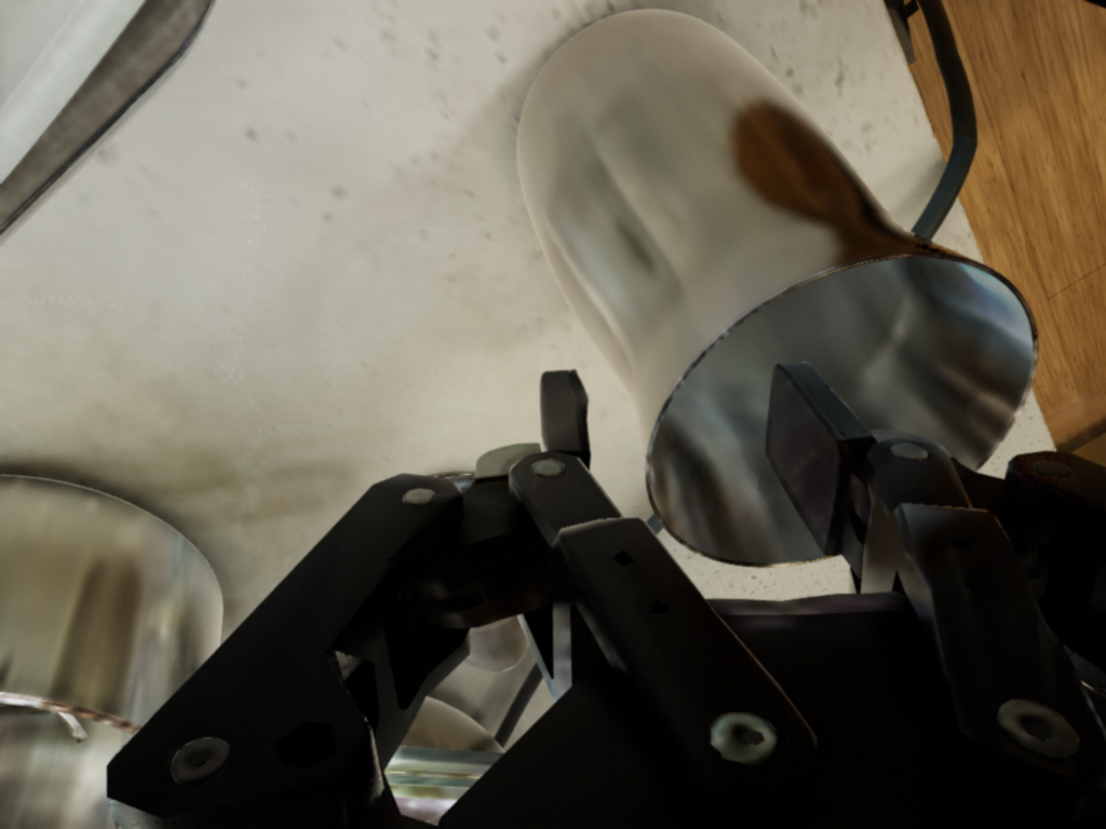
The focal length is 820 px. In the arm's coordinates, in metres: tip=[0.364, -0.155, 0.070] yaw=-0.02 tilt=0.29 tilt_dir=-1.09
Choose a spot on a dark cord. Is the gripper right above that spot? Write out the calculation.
Dark cord: at (942, 201)
Spot straight below the gripper: (540, 131)
Offset right in the picture ~ 0.151 m
Offset up in the picture ~ -0.035 m
Picture right, in the arm's axes = (cos(yaw), sin(yaw)) = (cos(-0.02), sin(-0.02)) = (1.000, -0.020)
Picture up, in the arm's axes = (-sin(yaw), cos(yaw)) = (0.020, 1.000)
Move = offset right * picture right + offset up * picture up = 0.151 * (1.000, -0.020) + (-0.035) * (0.020, 1.000) = (0.150, -0.038) m
New position = tip + move = (0.364, -0.155) + (0.150, -0.038) = (0.514, -0.193) m
Length of the move = sqrt(0.150**2 + (-0.038)**2) = 0.155 m
Lined up (within 0.02 m)? 0.155 >= 0.02, so no
